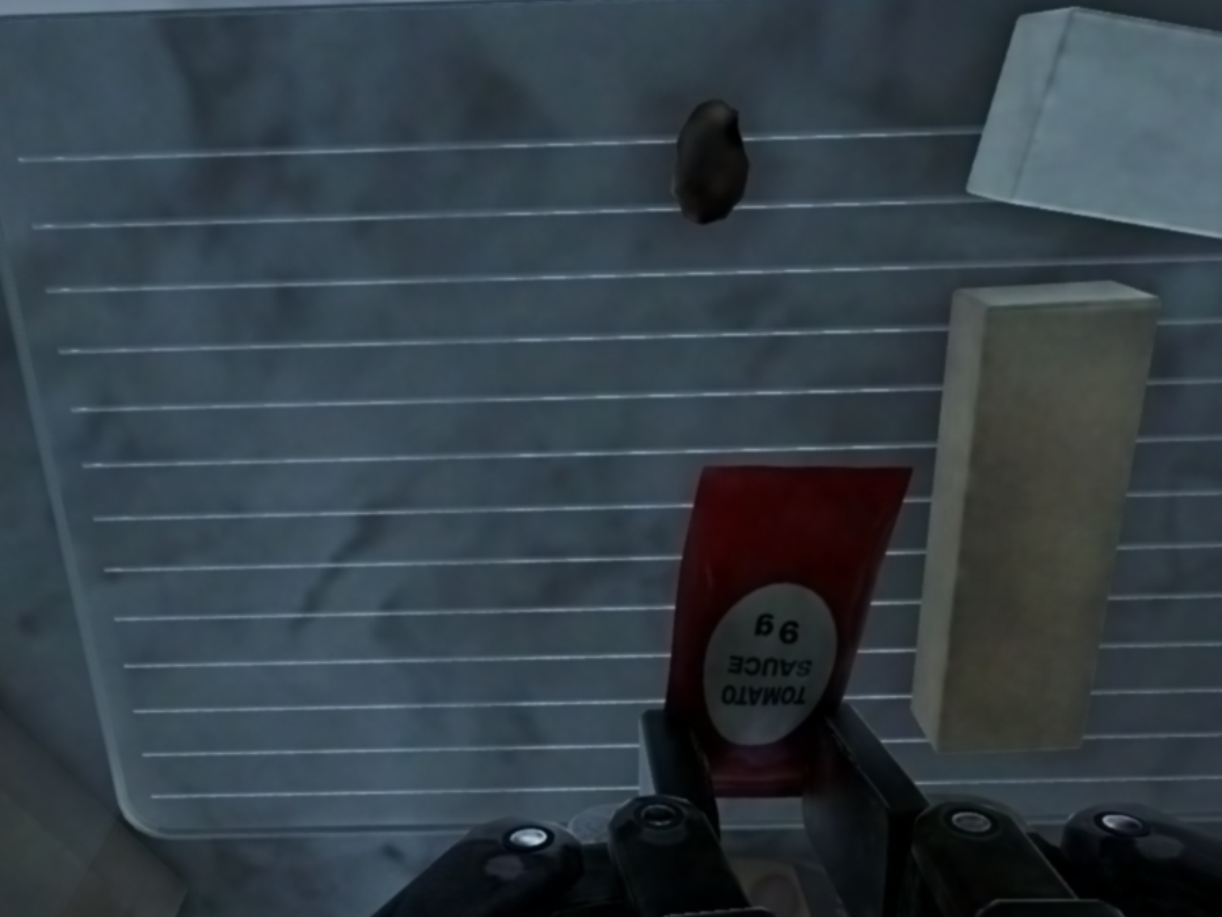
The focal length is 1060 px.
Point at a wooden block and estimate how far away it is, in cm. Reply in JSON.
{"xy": [1031, 375], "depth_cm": 15.4}
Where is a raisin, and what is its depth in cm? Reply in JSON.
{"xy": [704, 185], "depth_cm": 15.3}
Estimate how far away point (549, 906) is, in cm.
11.2
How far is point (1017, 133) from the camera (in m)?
0.142
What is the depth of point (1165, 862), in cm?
11.0
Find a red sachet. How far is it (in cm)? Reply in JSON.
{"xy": [769, 662], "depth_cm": 15.1}
